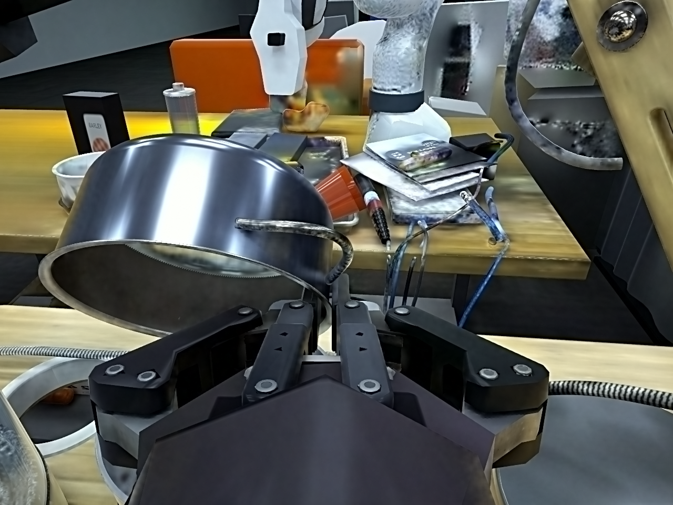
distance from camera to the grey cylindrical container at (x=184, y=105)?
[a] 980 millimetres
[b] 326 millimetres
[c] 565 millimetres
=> a
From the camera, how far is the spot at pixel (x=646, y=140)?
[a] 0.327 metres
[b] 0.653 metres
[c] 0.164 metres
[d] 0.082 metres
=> c
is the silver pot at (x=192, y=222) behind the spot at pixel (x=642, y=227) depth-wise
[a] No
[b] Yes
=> a
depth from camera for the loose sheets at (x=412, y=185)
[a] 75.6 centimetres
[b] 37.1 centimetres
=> a
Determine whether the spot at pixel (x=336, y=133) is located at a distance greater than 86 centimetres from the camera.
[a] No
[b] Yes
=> b
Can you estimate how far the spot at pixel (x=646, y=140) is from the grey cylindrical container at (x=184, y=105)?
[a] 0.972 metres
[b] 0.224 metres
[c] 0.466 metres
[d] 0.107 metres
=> a
